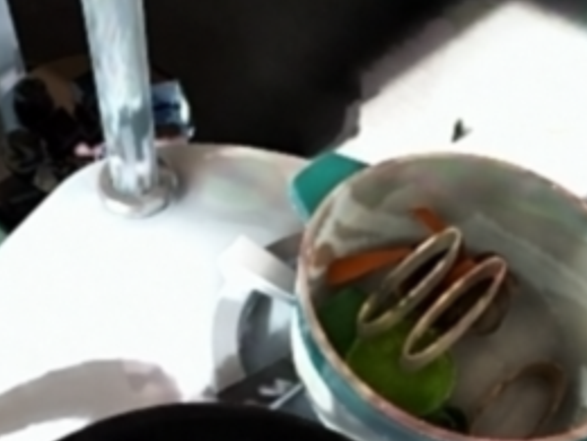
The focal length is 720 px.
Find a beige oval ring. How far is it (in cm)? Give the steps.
Location: (414, 365)
Edges: (402, 370), (502, 258)
Span in the image = sqrt((502 - 402)^2 + (370 - 258)^2) = 150 px
True span: about 5.9 cm
Distance from the camera = focal length * true span / span in the image = 720 * 5.9 / 150 = 28.3 cm
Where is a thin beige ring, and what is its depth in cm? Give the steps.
Location: (452, 234)
Edges: (357, 336), (460, 233)
Span in the image = sqrt((460 - 357)^2 + (336 - 233)^2) = 146 px
True span: about 5.8 cm
Distance from the camera = focal length * true span / span in the image = 720 * 5.8 / 146 = 28.6 cm
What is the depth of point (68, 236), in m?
0.367
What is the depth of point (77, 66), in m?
1.681
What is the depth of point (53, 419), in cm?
31.2
